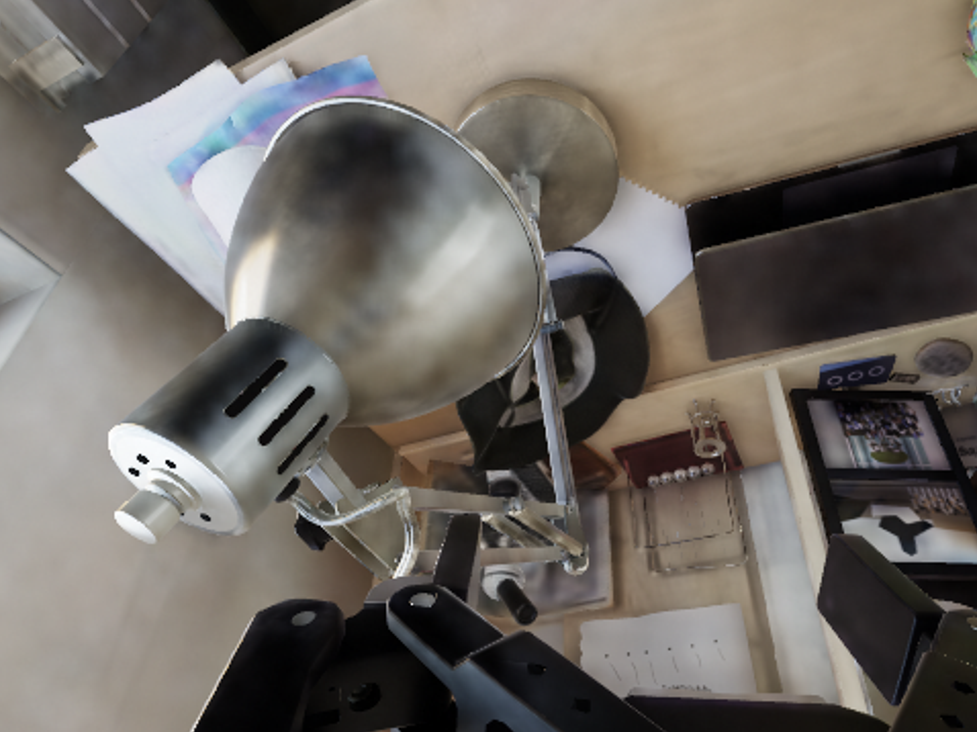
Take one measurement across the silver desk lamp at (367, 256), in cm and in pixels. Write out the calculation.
Actual span ≈ 18.2 cm
Opposite edges: (344, 547), (380, 98)
Apparent span = √((380 − 344)² + (547 − 98)²) = 450 px
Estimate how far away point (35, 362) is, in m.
0.709
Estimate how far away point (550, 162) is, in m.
0.603
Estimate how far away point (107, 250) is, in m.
0.820
